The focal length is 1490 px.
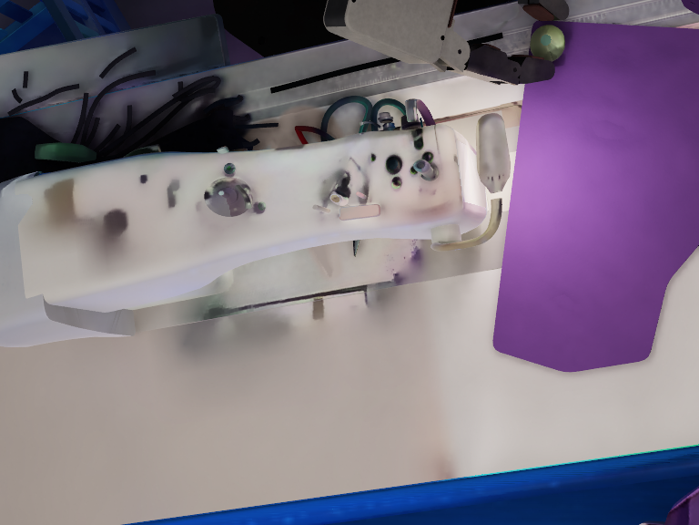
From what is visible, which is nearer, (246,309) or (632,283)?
(632,283)

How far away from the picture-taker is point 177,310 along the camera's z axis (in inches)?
69.01

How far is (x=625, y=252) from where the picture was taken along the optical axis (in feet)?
5.248

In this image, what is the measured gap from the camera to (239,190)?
1.497 m

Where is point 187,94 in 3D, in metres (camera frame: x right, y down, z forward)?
(-0.193, -0.200, 1.772)

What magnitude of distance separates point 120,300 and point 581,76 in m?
0.562

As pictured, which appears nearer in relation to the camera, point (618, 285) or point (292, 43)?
point (618, 285)

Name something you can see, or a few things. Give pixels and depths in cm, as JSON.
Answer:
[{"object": "pale green ball", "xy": [544, 36], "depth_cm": 161.9}, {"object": "lamp", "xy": [495, 147], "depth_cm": 145.9}, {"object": "green handled scissors", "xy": [372, 118], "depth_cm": 169.5}, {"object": "black strip", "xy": [349, 70], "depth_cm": 171.7}]

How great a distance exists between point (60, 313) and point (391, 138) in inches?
16.28

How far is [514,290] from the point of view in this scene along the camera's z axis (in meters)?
1.632

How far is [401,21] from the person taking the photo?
1.476 meters

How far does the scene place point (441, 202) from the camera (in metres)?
1.450

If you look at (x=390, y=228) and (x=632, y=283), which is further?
(x=632, y=283)

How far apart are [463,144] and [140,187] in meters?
0.337

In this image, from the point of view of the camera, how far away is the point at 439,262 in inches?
65.53

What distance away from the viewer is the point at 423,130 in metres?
1.460

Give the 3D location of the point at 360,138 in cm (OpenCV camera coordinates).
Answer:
(1.1, -12.3, 147.8)

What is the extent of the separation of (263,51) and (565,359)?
87.5 cm
